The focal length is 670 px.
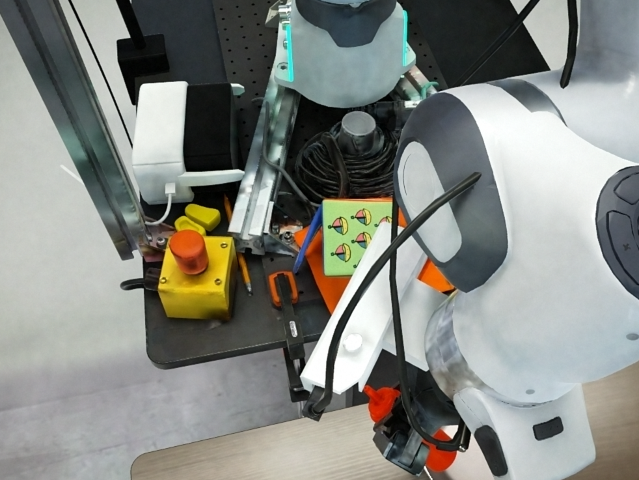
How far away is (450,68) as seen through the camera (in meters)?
0.980

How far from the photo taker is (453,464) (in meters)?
0.686

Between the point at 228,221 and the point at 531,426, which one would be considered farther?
the point at 228,221

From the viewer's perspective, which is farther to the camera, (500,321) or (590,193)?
(500,321)

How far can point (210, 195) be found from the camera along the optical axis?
2.801 ft

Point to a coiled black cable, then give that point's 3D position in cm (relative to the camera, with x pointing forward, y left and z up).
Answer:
[349, 169], at (79.5, -3.5, 8.4)

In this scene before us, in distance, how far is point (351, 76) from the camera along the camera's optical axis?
2.652 ft

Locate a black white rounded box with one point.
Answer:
(198, 137)

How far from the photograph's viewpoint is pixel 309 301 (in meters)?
0.753

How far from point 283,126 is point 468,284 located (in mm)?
528

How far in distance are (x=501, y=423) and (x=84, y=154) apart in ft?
1.530

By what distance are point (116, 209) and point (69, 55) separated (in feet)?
0.721

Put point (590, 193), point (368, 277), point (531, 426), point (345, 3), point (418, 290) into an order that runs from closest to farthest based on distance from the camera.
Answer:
point (590, 193) < point (368, 277) < point (531, 426) < point (418, 290) < point (345, 3)

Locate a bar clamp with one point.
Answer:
(294, 334)

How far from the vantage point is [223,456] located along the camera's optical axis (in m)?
0.696

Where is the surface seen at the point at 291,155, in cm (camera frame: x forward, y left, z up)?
(87.4, 3.6, 10.9)

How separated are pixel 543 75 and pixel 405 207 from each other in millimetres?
109

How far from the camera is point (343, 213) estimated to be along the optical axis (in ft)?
2.243

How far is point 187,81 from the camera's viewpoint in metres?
0.978

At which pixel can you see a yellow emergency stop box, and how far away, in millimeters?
[213,262], 728 millimeters

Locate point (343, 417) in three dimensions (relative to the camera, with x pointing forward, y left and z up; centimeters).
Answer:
(71.8, -2.5, -19.0)
